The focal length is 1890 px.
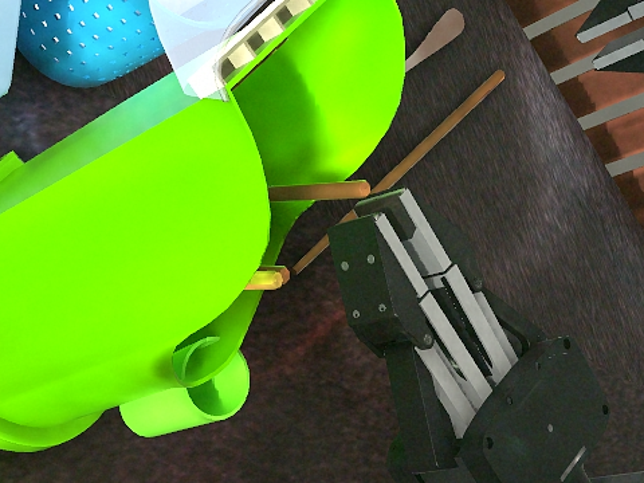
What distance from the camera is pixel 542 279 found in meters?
1.168

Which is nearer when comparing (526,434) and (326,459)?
(526,434)

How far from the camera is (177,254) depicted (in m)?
0.721

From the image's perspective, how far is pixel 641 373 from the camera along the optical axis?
1.209 meters

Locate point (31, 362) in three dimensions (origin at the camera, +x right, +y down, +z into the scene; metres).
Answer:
(-0.125, 0.052, 0.818)

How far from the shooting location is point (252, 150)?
0.665 meters

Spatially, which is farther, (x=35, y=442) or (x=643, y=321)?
(x=643, y=321)

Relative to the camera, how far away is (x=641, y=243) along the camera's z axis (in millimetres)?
1243

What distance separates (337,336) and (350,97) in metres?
0.296

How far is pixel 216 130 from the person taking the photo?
670 mm

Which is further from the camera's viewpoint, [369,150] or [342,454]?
[342,454]

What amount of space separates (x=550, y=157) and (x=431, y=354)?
1.562 feet

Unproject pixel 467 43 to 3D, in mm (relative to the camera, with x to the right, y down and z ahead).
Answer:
(91, -123, 1177)

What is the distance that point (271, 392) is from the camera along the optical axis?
1.001 m

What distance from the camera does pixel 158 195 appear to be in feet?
2.314

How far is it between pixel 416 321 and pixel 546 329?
1.415 feet

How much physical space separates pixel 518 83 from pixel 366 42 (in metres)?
0.465

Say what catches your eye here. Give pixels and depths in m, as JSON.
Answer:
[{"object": "spoon", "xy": [446, 24], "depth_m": 1.156}, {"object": "chopstick", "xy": [338, 192], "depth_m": 0.753}]
